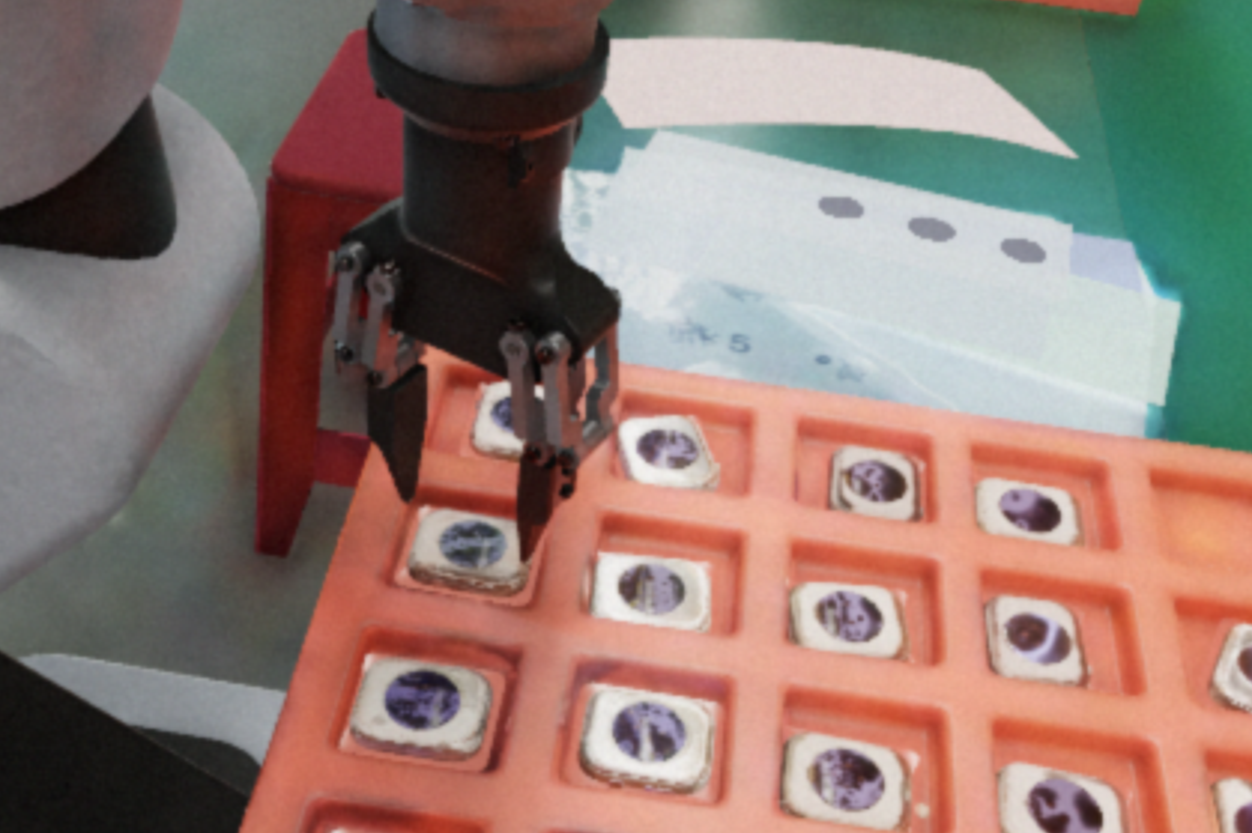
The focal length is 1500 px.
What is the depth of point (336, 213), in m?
1.335
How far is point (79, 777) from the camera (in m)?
0.870
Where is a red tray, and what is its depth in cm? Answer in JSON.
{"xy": [1145, 592], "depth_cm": 58.2}
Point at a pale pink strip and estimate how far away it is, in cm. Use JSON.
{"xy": [655, 76], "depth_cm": 88.7}
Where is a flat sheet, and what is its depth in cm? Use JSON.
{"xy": [754, 267], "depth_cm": 75.2}
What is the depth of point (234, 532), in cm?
163.1
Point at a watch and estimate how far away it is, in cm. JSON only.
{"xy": [1038, 807], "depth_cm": 50.5}
